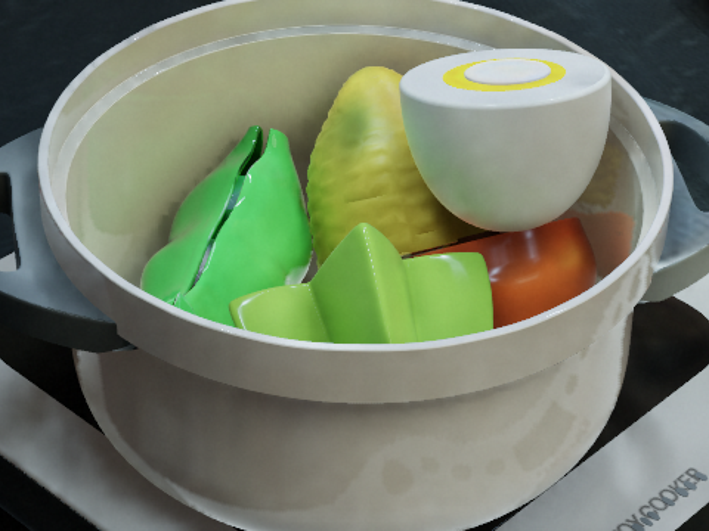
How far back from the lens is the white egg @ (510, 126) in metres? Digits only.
0.390
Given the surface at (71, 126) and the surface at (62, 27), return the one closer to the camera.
surface at (71, 126)
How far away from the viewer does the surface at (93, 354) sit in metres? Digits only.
0.389
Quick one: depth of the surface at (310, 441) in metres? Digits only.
0.366
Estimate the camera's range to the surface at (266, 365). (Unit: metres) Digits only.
0.352
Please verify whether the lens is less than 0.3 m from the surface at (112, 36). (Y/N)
N
